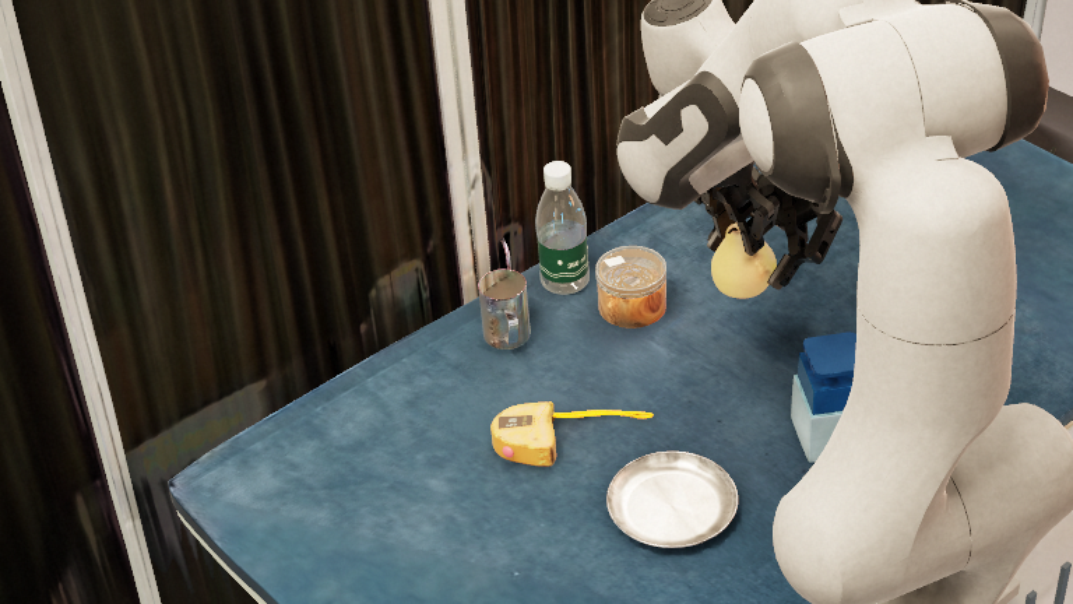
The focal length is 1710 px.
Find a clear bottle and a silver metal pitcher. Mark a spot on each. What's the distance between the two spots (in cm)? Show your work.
Clear bottle: at (567, 250), depth ~ 203.4 cm
Silver metal pitcher: at (499, 327), depth ~ 198.8 cm
Offset in the image plane ~ 12.1 cm
Depth offset = 203.4 - 198.8 = 4.6 cm
Straight-line distance = sqrt(offset in the image plane**2 + depth offset**2) = sqrt(12.1**2 + 4.6**2) = 12.9 cm
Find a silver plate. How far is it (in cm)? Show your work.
Location: (641, 508)
Edge pixels: (606, 499), (737, 499)
Apparent size = 737 - 606 = 131 px
Real size ~ 13.7 cm
Depth = focal length * real size / apparent size = 1710 * 13.7 / 131 = 178.8 cm
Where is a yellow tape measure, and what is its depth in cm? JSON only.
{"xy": [528, 445], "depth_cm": 184.5}
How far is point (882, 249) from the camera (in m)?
1.166
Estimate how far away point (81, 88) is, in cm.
169.8
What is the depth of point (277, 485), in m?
1.866
